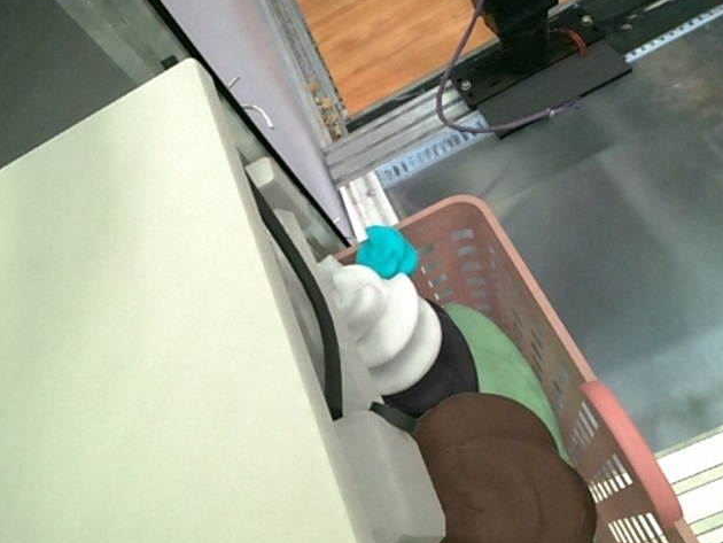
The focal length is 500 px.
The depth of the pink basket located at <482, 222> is 38.8 cm.
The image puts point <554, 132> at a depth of 61.2 cm.
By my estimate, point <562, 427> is 42.2 cm from the camera.
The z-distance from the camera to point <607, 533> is 41.7 cm.
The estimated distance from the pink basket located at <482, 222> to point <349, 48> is 56.6 cm.
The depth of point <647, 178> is 54.4 cm.
